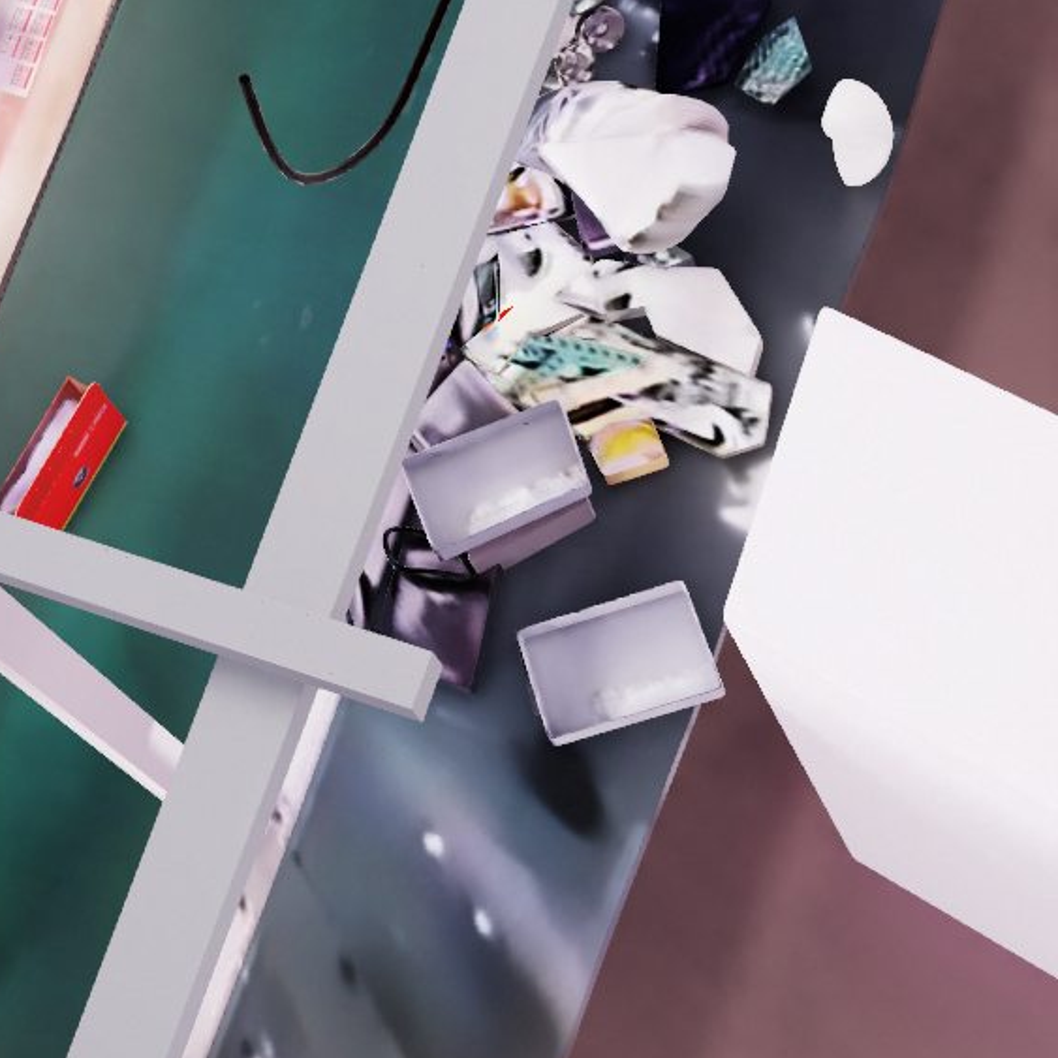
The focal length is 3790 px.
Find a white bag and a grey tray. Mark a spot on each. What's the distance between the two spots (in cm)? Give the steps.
White bag: at (609, 156), depth ≈ 349.1 cm
Grey tray: at (504, 474), depth ≈ 346.6 cm
Gap in the image plane ≈ 30.8 cm
Depth gap = 349.1 - 346.6 = 2.5 cm
Total distance = √(gap in the image plane² + depth gap²) = √(30.8² + 2.5²) = 30.9 cm
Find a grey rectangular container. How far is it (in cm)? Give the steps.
Pixel: (587, 692)
Edges: (533, 690), (704, 637)
Span in the image = √((704 - 533)² + (690 - 637)²) = 179 px
True span ≈ 16.0 cm
Distance from the camera = focal length × true span / span in the image = 3790 × 16.0 / 179 = 338.8 cm
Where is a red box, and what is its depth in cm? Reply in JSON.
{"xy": [55, 483], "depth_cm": 356.1}
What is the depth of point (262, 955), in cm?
344.7
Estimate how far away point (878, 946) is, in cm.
403.7
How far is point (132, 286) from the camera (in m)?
3.69
